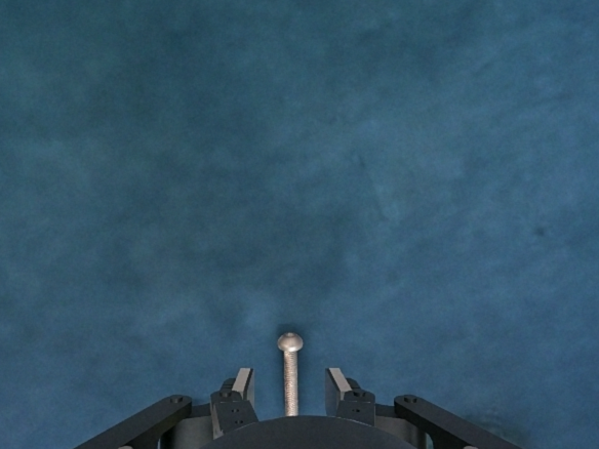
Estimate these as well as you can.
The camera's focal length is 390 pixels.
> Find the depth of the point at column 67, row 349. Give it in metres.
~0.237 metres.
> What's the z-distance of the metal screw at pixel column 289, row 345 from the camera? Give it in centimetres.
~22.7 centimetres.
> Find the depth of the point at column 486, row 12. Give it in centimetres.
~22.3 centimetres.
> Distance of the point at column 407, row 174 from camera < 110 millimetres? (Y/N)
N.
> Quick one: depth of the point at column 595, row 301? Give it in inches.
~9.7 inches.
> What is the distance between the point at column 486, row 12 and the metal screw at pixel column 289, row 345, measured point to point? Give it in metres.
~0.216 metres.
